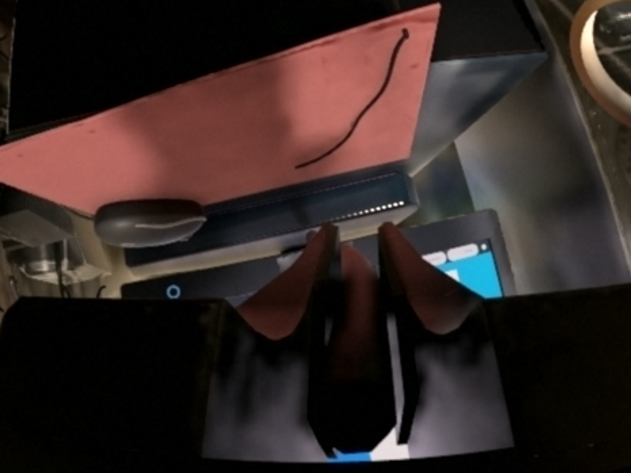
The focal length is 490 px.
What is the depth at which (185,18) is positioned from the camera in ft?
0.768

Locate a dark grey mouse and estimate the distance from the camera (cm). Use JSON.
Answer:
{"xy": [161, 220], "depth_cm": 36.4}

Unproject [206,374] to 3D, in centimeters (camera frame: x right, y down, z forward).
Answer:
(-0.7, 0.9, 3.2)

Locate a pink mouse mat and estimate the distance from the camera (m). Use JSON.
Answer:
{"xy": [215, 114], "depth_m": 0.242}

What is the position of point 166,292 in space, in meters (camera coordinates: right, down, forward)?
(-0.158, 0.062, 0.503)

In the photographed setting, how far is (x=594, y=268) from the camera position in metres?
0.360

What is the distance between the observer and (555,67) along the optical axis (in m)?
0.334

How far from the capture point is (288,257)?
51.8 centimetres

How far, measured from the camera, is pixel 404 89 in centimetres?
26.0

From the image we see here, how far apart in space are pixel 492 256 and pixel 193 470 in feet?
1.808

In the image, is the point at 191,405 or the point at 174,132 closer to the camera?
the point at 191,405

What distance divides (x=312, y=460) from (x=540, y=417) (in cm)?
6.7

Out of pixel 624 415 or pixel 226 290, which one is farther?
pixel 226 290

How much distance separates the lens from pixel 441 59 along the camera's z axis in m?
0.246

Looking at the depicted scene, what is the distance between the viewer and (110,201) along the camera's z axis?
13.84 inches

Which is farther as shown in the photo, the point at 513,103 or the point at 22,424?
the point at 513,103

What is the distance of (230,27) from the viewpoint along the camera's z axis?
0.236m

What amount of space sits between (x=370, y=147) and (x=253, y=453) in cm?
33.1

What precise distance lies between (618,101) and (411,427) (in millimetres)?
228
